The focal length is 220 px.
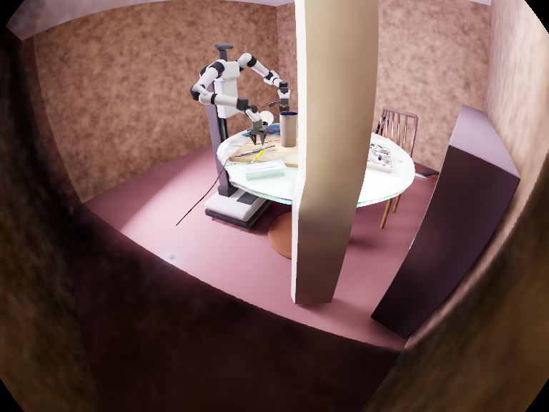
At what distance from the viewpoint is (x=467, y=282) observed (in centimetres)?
59.7

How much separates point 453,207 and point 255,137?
3.316 feet

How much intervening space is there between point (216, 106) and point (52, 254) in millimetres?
1874

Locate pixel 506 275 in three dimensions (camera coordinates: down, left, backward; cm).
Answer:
(17.2, -58.0, -32.0)

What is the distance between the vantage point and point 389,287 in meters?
0.966

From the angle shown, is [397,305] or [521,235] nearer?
[521,235]

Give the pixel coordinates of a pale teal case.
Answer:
(271, 167)

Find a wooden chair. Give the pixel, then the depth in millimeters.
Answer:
[414, 129], 1489 millimeters

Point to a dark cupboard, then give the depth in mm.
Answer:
[444, 247], 666 mm

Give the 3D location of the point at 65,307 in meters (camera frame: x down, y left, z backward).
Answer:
(0.742, 1.534, -1.000)

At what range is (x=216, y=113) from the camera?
5.106 ft

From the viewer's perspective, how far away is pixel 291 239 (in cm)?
172.6

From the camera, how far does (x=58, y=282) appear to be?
108.1cm

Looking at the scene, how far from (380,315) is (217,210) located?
1.499 meters

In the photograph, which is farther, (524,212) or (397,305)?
(397,305)

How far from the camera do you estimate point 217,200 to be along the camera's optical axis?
1950mm

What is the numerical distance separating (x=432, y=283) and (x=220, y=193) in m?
1.772

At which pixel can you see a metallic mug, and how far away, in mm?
(289, 118), 1222 mm

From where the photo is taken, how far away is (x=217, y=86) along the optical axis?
137.3cm

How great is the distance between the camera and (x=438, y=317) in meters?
0.723

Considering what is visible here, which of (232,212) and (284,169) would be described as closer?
(284,169)
